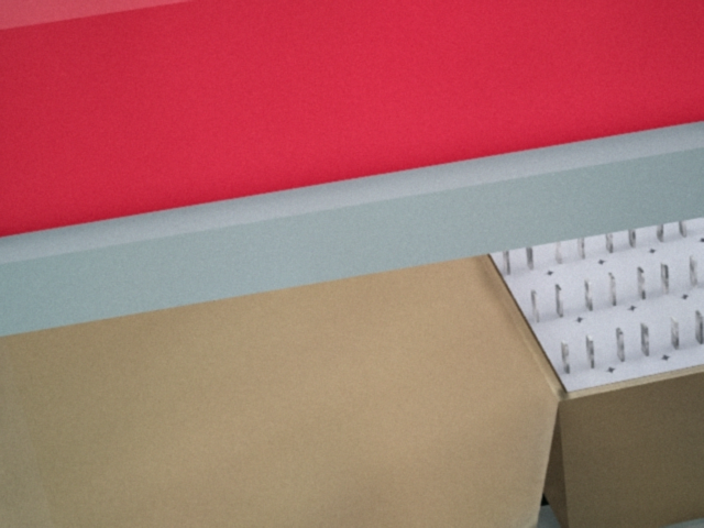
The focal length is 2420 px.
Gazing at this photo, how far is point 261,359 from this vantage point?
1218 mm

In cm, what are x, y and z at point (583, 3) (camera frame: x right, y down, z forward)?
(5.6, -6.3, 58.6)

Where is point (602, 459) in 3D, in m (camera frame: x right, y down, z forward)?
(0.116, 0.091, 1.127)

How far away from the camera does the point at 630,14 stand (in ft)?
1.935

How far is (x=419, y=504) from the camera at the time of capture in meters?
1.082

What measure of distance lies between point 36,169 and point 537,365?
0.574 metres

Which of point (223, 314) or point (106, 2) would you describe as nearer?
point (106, 2)

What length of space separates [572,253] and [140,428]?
0.811 ft

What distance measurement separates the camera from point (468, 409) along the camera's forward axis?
1123 mm

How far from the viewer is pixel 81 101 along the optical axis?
0.576 meters

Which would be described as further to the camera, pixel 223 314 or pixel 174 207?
pixel 223 314

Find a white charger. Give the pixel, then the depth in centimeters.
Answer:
(644, 286), 122.6 centimeters

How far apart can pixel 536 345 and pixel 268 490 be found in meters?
0.143

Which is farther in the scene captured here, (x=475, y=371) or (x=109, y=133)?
(x=475, y=371)

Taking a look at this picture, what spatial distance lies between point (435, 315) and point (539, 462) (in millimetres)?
139

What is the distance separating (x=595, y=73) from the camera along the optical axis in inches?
23.47

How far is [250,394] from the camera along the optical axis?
3.928 feet

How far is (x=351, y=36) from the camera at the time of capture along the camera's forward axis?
58.0 cm
